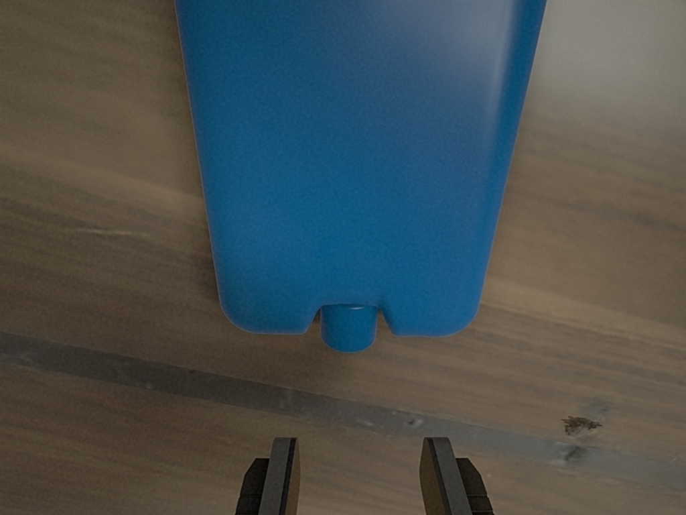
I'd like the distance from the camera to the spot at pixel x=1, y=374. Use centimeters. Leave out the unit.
16.8
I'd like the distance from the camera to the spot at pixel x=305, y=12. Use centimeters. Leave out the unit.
8.4
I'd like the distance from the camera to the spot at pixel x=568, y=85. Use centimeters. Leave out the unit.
11.5
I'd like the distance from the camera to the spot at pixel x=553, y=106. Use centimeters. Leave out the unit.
11.7
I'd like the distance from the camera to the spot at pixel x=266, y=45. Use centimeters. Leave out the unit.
8.7
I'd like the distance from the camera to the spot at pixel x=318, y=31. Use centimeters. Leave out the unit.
8.6
